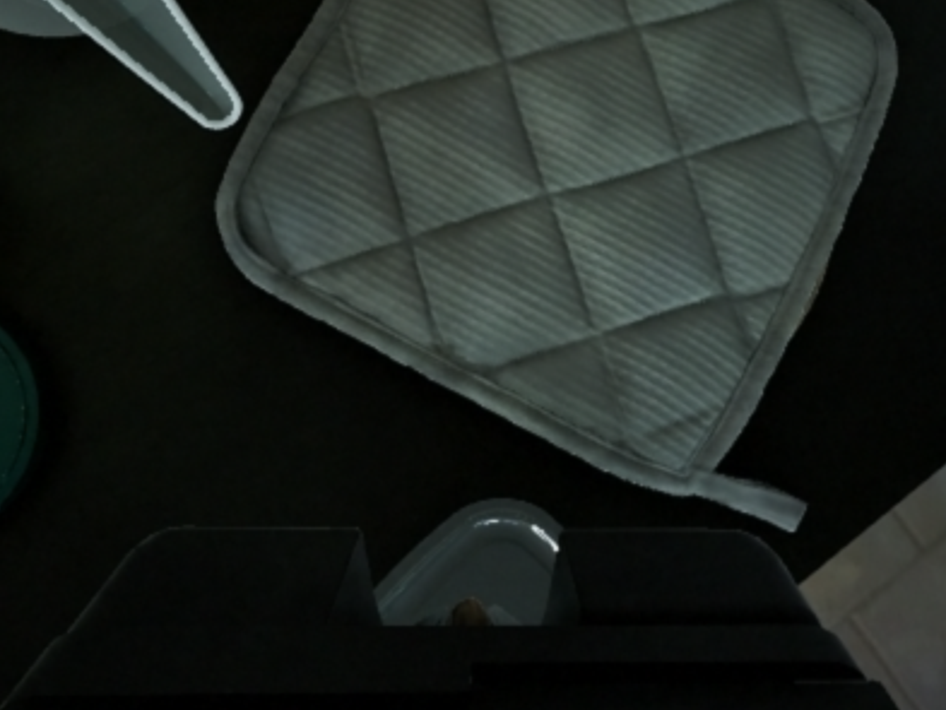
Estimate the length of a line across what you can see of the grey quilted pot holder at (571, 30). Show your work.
True size: about 20.8 cm
Edge pixels: (313, 21), (817, 274)
Size in pixels = sqrt((817 - 313)^2 + (274 - 21)^2) = 564 px
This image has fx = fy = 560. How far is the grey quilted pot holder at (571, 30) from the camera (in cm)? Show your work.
Depth = focal length * true size / size in pixels = 560 * 20.8 / 564 = 20.7 cm
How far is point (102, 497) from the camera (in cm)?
20.1
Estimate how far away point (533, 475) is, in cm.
21.1
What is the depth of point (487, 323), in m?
0.195
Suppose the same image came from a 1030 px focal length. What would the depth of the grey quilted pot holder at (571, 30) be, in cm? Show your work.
Depth = focal length * true size / size in pixels = 1030 * 20.8 / 564 = 38.0 cm
